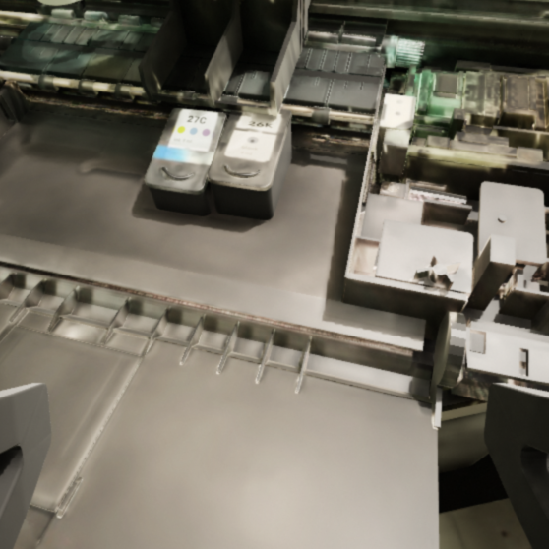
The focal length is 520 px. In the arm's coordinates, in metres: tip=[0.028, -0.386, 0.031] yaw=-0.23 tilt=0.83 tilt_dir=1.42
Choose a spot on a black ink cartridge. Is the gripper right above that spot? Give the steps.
Black ink cartridge: at (264, 152)
Going straight down, the gripper lands at: (279, 481)
Error right in the image ~ -0.002 m
Error up in the image ~ 0.152 m
Image right, in the arm's axes = (cos(yaw), sin(yaw)) = (cos(-0.23), sin(-0.23)) = (0.974, -0.228)
Image up, in the arm's axes = (-sin(yaw), cos(yaw)) = (0.228, 0.974)
Move = error right * image right + error up * image up = -0.002 * (0.974, -0.228) + 0.152 * (0.228, 0.974) = (0.033, 0.149) m
Target = tip + move = (0.028, -0.386) + (0.033, 0.149) = (0.061, -0.237) m
Distance to move = sqrt(0.033**2 + 0.149**2) = 0.153 m
Lined up (within 0.02 m)? 0.153 >= 0.02, so no
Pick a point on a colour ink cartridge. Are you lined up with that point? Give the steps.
Colour ink cartridge: at (186, 160)
Going straight down, the gripper lands at: (279, 481)
Error right in the image ~ -0.043 m
Error up in the image ~ 0.152 m
Image right, in the arm's axes = (cos(yaw), sin(yaw)) = (cos(-0.23), sin(-0.23)) = (0.974, -0.228)
Image up, in the arm's axes = (-sin(yaw), cos(yaw)) = (0.228, 0.974)
Move = error right * image right + error up * image up = -0.043 * (0.974, -0.228) + 0.152 * (0.228, 0.974) = (-0.007, 0.158) m
Target = tip + move = (0.028, -0.386) + (-0.007, 0.158) = (0.021, -0.228) m
Distance to move = sqrt((-0.007)**2 + 0.158**2) = 0.158 m
Lined up (within 0.02 m)? 0.158 >= 0.02, so no
